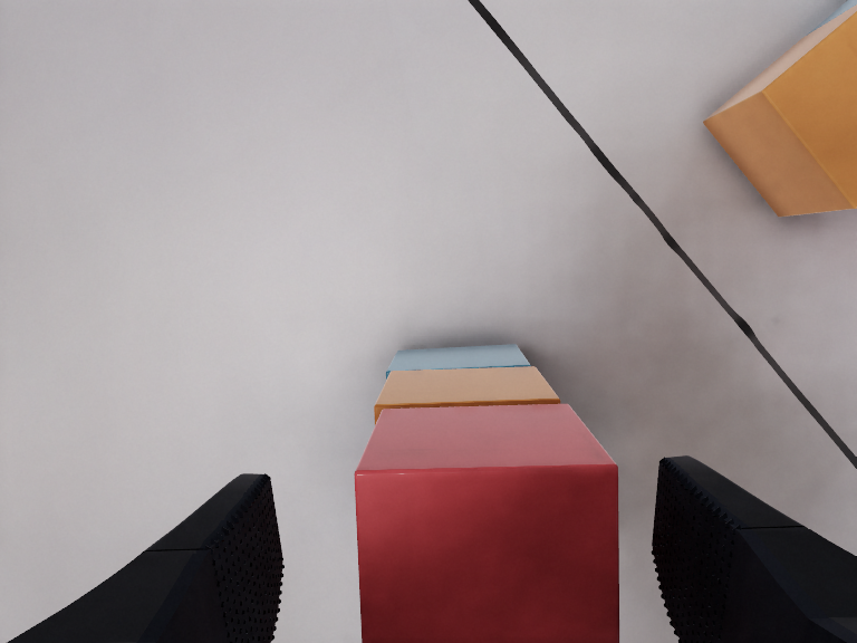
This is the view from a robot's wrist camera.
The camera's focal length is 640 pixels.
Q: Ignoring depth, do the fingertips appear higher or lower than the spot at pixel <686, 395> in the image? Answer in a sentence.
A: The fingertips are lower in the image.
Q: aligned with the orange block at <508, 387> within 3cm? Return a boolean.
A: true
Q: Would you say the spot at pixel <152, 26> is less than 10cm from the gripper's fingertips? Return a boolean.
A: false
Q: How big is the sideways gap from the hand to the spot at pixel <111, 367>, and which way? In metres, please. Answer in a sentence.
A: The lateral offset of the spot at pixel <111, 367> from the gripper fingertips is 0.118m left.
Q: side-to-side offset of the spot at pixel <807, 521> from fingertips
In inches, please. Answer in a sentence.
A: In the left-right direction, the spot at pixel <807, 521> is displaced from the claw by 4.8in right.
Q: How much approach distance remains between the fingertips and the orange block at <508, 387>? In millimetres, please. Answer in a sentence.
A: In the pointing direction, the distance still to close between the jaws and the orange block at <508, 387> is 31mm.
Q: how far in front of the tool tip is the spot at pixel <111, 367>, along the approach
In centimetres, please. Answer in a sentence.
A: The spot at pixel <111, 367> lies ahead of the gripper tips, along the gripper axis, by 9.8cm.
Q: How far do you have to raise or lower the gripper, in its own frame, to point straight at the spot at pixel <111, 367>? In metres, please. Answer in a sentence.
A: The TCP, moving up or down in the end effector's frame to center on the spot at pixel <111, 367>, needs to go 0.016m down.
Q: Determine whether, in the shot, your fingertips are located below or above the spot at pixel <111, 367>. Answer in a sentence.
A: In the shot, the fingertips are below the spot at pixel <111, 367>.
